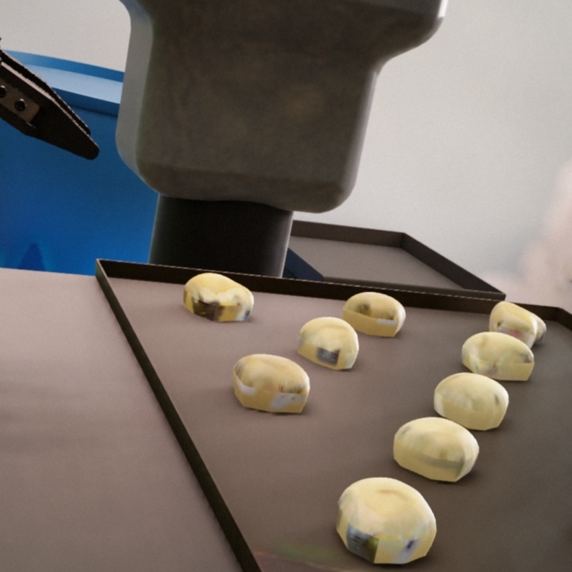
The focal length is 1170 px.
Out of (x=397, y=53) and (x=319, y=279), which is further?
(x=319, y=279)

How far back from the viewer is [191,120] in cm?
99.6

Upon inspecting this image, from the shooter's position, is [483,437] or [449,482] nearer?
[449,482]

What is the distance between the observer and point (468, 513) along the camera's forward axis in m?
0.549

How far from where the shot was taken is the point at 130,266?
33.06 inches

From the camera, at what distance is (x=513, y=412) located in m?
0.709

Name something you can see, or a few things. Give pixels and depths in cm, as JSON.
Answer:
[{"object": "pale rounded chunk", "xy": [450, 460], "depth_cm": 57.8}]

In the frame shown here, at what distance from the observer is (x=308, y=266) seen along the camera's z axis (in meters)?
2.262

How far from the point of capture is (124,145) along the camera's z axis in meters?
1.064

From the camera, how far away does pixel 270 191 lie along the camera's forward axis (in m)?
1.044

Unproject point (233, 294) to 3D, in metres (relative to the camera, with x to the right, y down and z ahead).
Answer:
(-0.035, 0.006, 0.782)

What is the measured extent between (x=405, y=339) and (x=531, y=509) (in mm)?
265

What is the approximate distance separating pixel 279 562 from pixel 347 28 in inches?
24.99

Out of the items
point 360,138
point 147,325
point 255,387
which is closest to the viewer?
point 255,387

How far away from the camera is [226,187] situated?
3.378 ft

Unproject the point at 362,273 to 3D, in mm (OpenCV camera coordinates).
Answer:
(160, -26, 2446)

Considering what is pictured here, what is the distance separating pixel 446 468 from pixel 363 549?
0.109 metres

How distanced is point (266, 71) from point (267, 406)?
0.450 m
